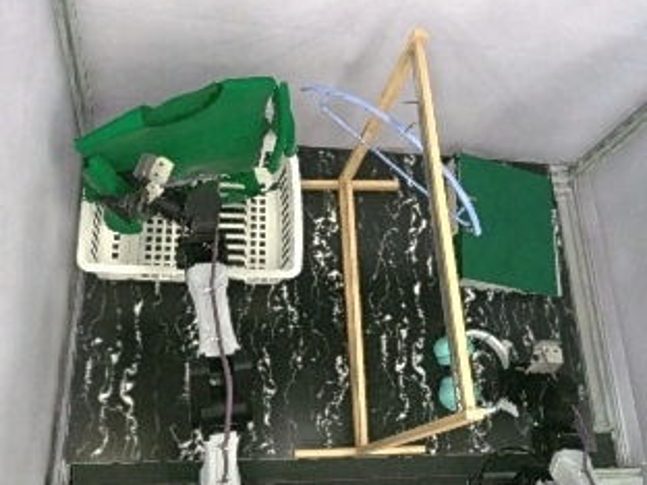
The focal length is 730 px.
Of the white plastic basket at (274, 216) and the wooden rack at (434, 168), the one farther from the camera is the white plastic basket.
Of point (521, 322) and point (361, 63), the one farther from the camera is point (521, 322).
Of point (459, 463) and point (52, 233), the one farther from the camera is point (459, 463).
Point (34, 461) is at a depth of 1.30 m.
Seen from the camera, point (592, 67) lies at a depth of 1.48 m.
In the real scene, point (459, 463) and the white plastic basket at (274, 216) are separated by 0.66 m, point to point.
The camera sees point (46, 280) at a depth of 1.30 m.
